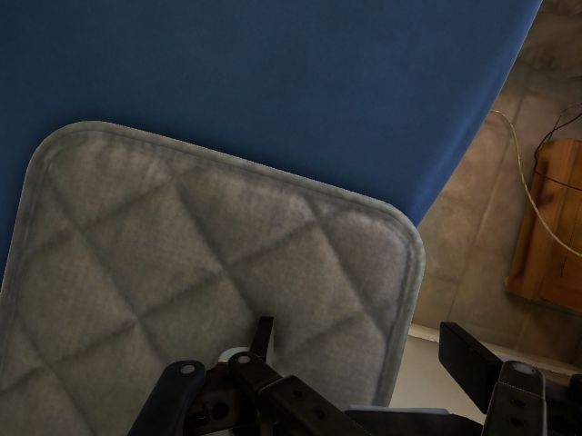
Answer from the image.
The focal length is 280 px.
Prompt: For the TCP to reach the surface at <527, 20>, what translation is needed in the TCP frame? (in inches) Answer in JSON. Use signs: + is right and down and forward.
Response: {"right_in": 3.8, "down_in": -6.6, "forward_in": 0.4}

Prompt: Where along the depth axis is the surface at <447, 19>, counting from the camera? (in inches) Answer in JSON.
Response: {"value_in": 5.9}

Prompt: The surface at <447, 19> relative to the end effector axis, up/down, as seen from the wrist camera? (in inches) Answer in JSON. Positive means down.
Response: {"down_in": -6.6}

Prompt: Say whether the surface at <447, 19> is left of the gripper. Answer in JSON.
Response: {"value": false}

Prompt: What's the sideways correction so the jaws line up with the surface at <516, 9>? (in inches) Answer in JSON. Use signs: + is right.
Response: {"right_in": 3.4}

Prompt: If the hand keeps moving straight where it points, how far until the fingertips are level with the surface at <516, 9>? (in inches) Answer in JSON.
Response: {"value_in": 0.3}

